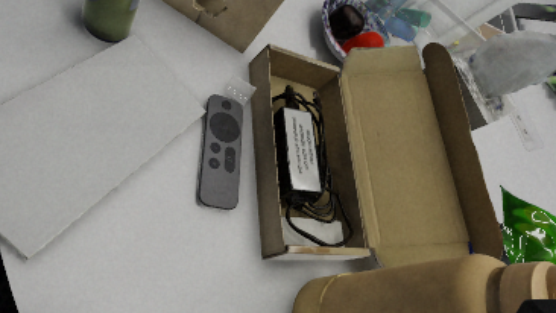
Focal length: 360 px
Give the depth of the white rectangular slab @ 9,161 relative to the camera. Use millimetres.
289 millimetres
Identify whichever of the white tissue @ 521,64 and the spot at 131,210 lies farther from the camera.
The white tissue @ 521,64
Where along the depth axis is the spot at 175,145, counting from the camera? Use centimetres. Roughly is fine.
39 centimetres
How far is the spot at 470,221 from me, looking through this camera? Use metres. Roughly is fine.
0.45 metres
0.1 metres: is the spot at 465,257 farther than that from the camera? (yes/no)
Yes
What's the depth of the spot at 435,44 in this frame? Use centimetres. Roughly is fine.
53 centimetres
